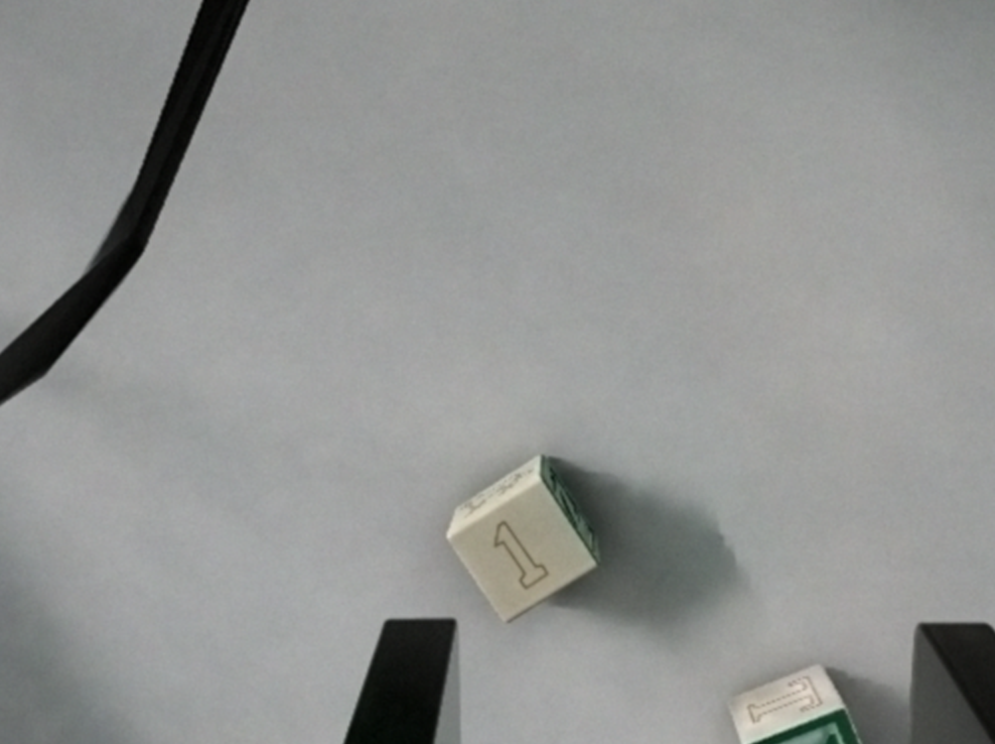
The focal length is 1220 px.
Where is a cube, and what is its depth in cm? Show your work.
Location: (513, 530)
Endpoints: (490, 488), (557, 592)
Size in the image = √((557 − 490)² + (592 − 488)²) = 124 px
Physical size ≈ 3.6 cm
Distance = focal length × physical size / size in the image = 1220 × 3.6 / 124 = 35.4 cm
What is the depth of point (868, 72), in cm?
33.9
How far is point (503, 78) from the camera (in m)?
0.34
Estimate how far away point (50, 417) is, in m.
0.35
